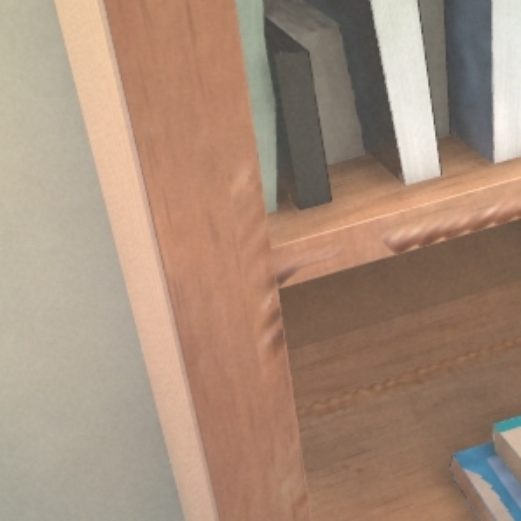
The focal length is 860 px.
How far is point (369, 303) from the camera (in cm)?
79.8
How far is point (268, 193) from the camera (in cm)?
38.9
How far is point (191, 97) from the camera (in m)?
0.26
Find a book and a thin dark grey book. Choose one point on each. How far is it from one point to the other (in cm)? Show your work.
Book: at (486, 499), depth: about 58.5 cm
Thin dark grey book: at (296, 173), depth: about 38.2 cm
Difference across the image: about 25.6 cm
Depth difference = 58.5 - 38.2 = 20.3 cm
Straight-line distance = sqrt(difference across the image^2 + depth difference^2) = sqrt(25.6^2 + 20.3^2) = 32.7 cm
